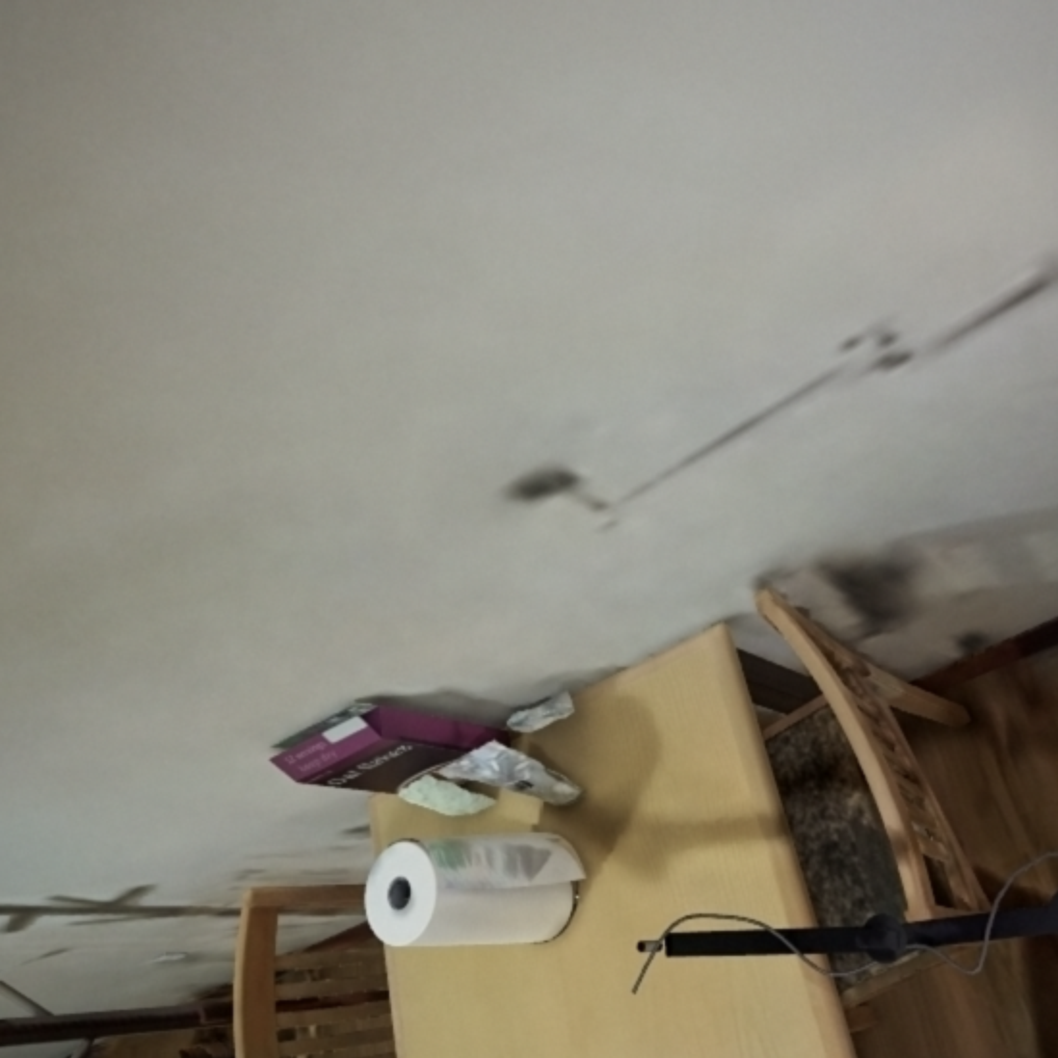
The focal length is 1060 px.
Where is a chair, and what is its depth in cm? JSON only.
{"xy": [263, 912], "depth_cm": 184.3}
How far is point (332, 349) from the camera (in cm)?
89.8
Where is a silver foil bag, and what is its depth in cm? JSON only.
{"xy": [538, 781], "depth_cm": 157.8}
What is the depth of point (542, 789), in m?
1.587
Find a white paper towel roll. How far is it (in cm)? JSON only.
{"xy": [469, 881], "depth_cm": 139.7}
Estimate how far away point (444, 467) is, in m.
1.083
